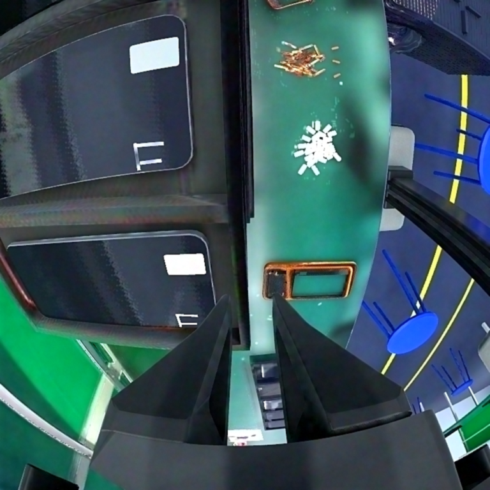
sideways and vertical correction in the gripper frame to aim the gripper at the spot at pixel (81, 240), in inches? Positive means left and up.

3.9, 0.8

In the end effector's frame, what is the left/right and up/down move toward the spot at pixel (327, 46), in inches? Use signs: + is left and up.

-4.2, 7.3

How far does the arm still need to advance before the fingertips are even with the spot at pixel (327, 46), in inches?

9.9

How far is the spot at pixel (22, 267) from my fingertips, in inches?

6.9

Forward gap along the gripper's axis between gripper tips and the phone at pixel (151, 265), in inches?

1.1

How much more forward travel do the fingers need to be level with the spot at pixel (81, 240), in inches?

1.1

